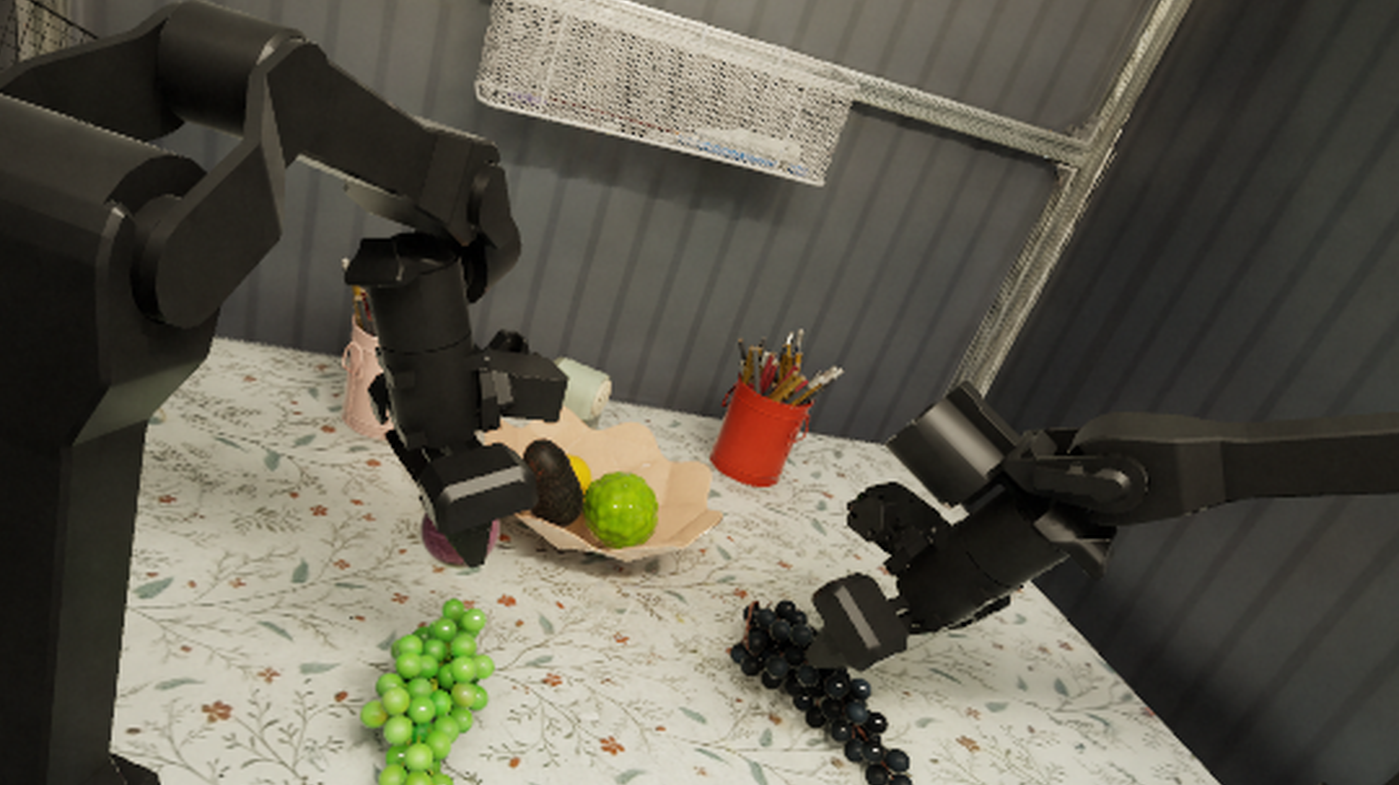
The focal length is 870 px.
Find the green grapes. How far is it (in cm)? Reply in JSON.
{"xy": [449, 656], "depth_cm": 64.5}
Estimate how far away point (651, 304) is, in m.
1.162
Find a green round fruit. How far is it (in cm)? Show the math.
Location: (623, 524)
Endpoints: (582, 510), (658, 510)
Apparent span = 658 − 582 = 76 px
Real span ≈ 7.2 cm
Depth = focal length × real span ÷ apparent span = 870 × 7.2 ÷ 76 = 82.4 cm
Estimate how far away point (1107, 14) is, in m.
1.044
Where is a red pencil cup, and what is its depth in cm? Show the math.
Location: (744, 446)
Endpoints: (723, 422), (792, 447)
Apparent span = √((792 − 723)² + (447 − 422)²) = 73 px
Real span ≈ 8.9 cm
Depth = focal length × real span ÷ apparent span = 870 × 8.9 ÷ 73 = 106.1 cm
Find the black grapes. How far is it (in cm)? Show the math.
Location: (781, 646)
Endpoints: (744, 616), (909, 761)
Apparent span = √((909 − 744)² + (761 − 616)²) = 220 px
Real span ≈ 17.5 cm
Depth = focal length × real span ÷ apparent span = 870 × 17.5 ÷ 220 = 69.2 cm
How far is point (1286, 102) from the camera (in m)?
0.890
